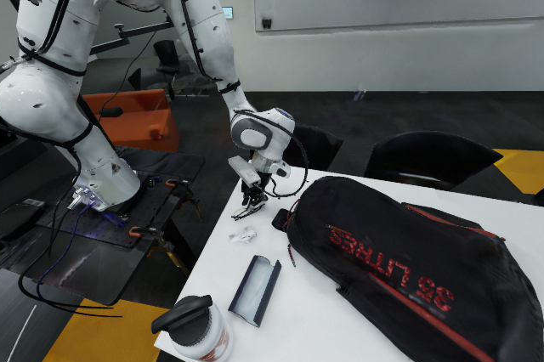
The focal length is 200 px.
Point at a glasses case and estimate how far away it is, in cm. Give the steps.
Position in the image: (253, 291)
Edges: (243, 320), (266, 258)
Apparent span = √((266 - 243)² + (320 - 258)²) = 66 px
Actual span ≈ 17.2 cm
Distance = focal length × actual span / apparent span = 200 × 17.2 / 66 = 52.1 cm
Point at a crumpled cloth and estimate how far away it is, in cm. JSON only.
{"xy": [246, 236], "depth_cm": 67.6}
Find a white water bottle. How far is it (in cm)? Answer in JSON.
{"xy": [215, 349], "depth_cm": 36.4}
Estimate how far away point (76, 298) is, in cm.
128.3
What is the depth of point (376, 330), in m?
0.489
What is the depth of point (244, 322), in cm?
52.0
